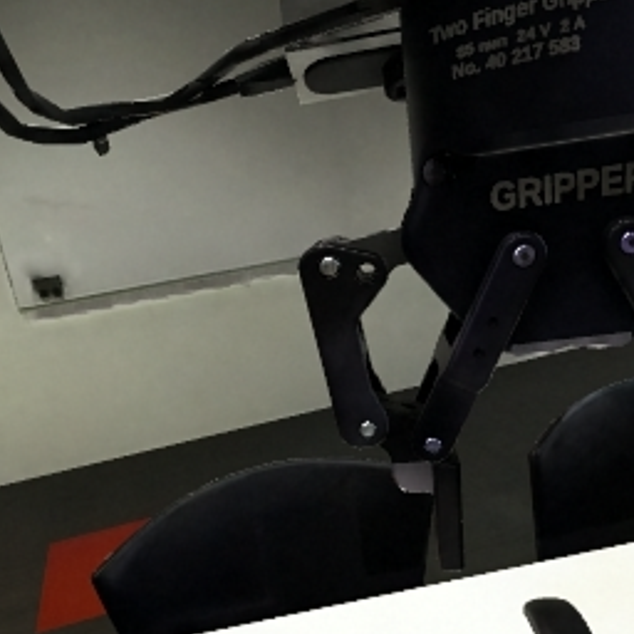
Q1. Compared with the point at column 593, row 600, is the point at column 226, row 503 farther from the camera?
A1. Yes.

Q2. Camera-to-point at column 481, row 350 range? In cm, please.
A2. The camera is separated from the point at column 481, row 350 by 18.0 cm.

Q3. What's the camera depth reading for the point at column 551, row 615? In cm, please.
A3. In camera coordinates, the point at column 551, row 615 has a depth of 23.1 cm.

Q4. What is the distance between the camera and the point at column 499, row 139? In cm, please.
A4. Measured from the camera, the point at column 499, row 139 is 15.8 cm away.

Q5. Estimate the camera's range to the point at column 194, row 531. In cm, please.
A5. The estimated depth of the point at column 194, row 531 from the camera is 86.2 cm.

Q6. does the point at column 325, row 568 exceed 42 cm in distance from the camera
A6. Yes.

